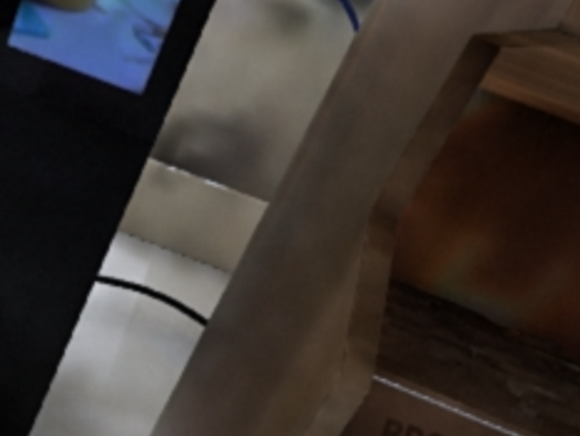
> Which is the closer of the two, the spot at pixel <245, 190> or the spot at pixel <312, 340>?
the spot at pixel <312, 340>
> Of the spot at pixel <379, 262> and the spot at pixel <33, 347>, which sits deeper in the scene?
the spot at pixel <33, 347>
> What distance is the spot at pixel <359, 118> from the camera at?
26.3 centimetres
> Depth to the spot at pixel <18, 292>, please.
26.5 centimetres
> Quick check: how far is the spot at pixel <18, 292> from the spot at pixel <312, 340>?
13.3 centimetres
> What distance separates the spot at pixel <491, 397> from the camera?
24.0 centimetres
